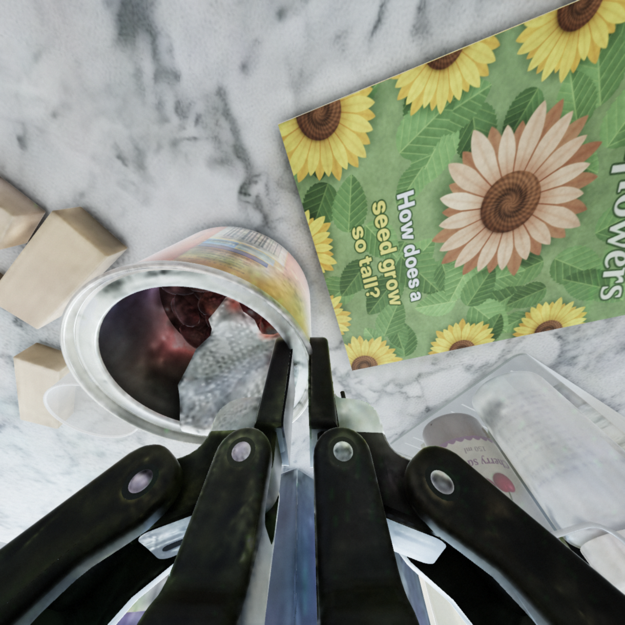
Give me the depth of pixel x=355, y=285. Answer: roughly 12.1 cm
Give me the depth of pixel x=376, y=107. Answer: roughly 8.6 cm
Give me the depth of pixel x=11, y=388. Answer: roughly 18.1 cm
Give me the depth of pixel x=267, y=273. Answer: roughly 8.2 cm
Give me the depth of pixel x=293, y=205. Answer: roughly 11.3 cm
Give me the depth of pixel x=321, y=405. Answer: roughly 6.0 cm
